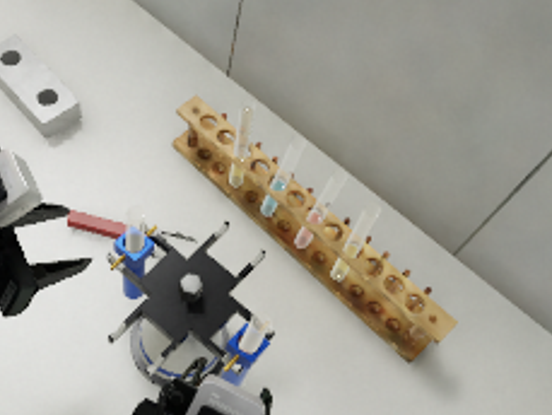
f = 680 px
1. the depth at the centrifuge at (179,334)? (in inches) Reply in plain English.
About 24.9 inches.
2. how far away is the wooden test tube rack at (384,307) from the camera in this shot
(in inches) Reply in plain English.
It's 33.2 inches away.
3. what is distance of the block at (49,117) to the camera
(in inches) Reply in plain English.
I'd estimate 34.1 inches.
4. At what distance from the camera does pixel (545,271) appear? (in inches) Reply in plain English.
About 32.9 inches from the camera.
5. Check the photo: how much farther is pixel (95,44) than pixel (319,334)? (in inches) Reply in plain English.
6.3 inches, approximately.
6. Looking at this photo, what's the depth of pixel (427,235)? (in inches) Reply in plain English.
Roughly 36.8 inches from the viewpoint.
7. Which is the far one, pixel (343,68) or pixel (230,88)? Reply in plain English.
Pixel (230,88) is farther.
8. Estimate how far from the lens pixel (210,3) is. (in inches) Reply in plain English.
Maybe 36.6 inches.
